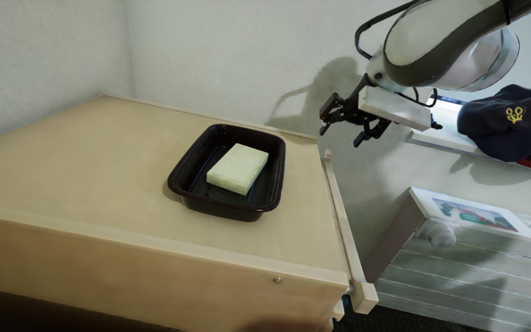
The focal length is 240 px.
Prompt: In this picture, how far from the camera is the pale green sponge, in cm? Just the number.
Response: 40.6

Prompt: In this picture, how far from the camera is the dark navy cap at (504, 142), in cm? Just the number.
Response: 58.1

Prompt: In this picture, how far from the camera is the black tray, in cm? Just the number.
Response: 40.3

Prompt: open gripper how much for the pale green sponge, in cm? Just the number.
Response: 7.0

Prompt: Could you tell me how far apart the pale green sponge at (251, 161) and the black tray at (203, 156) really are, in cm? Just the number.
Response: 8.2

